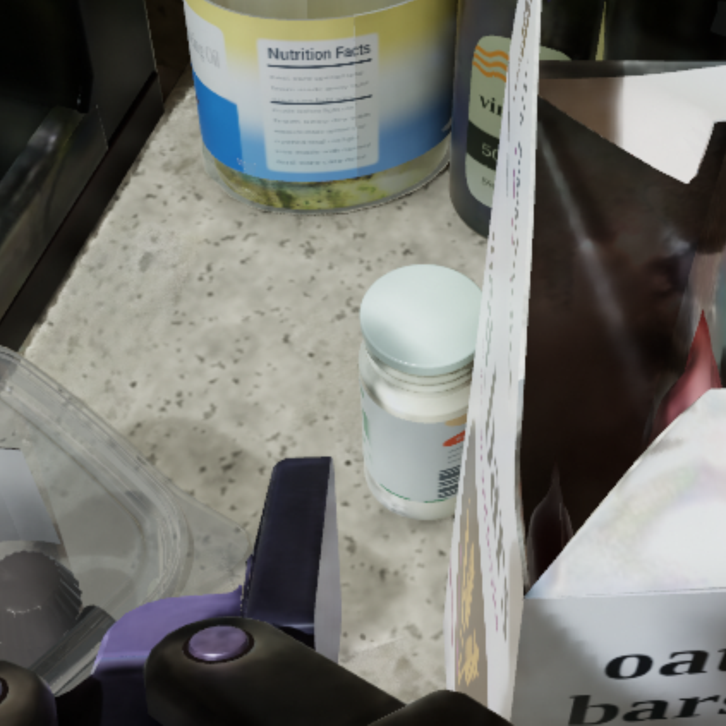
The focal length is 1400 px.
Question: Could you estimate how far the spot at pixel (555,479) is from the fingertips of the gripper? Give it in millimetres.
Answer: Roughly 225 millimetres.

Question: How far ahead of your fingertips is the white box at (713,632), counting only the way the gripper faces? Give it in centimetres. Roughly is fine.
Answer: Roughly 4 centimetres.

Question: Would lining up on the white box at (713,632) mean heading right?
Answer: Yes.

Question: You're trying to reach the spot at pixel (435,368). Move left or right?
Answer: Left.

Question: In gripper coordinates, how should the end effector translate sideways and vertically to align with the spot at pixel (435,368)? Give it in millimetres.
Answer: Left: 30 millimetres; down: 81 millimetres.

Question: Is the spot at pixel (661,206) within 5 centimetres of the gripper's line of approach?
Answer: Yes.

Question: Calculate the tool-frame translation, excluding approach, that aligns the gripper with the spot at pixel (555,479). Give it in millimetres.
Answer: Right: 3 millimetres; down: 95 millimetres.

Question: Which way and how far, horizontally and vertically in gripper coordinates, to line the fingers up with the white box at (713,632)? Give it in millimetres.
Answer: Right: 14 millimetres; down: 48 millimetres.

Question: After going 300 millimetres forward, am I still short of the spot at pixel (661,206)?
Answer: No.

